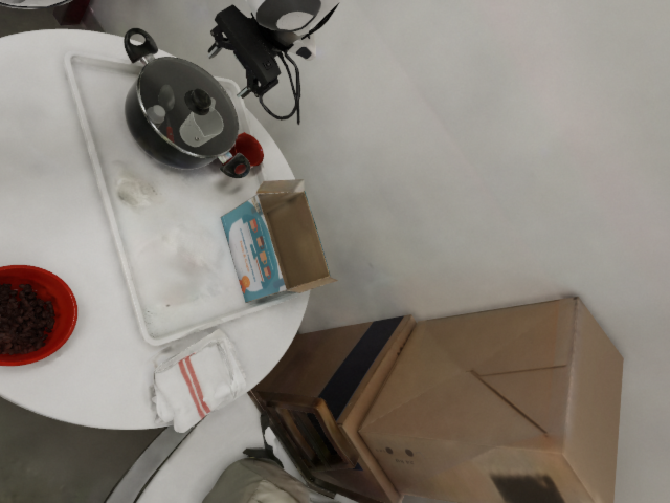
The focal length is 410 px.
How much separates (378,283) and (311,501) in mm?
776

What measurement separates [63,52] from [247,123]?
0.45 meters

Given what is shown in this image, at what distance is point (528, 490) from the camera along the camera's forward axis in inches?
36.65

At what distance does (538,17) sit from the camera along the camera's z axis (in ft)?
3.11

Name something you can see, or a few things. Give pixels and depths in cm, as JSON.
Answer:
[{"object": "glass pot lid", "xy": [191, 105], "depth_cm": 90.9}, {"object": "white towel", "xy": [185, 381], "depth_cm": 83.7}, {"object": "tall carton", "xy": [526, 389], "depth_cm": 100.7}, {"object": "cardboard box", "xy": [280, 261], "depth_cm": 115.3}, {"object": "red bowl", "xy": [16, 277], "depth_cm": 69.0}]

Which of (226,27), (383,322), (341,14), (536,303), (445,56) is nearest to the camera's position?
(226,27)

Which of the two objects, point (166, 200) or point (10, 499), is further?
point (10, 499)

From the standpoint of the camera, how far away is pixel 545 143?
1.06 meters

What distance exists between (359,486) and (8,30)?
6.616 feet

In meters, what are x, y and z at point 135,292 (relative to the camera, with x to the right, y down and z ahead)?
(-0.402, 0.084, 0.824)

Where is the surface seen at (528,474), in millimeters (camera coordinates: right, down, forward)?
(424, 488, 901)

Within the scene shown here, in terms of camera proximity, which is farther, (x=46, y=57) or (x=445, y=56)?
(x=445, y=56)

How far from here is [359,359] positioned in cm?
142.8

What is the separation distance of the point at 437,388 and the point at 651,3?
40.26 inches

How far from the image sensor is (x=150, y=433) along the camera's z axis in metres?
1.50

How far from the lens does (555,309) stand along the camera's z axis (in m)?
1.20

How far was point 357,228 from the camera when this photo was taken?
1510 millimetres

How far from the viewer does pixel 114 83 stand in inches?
36.91
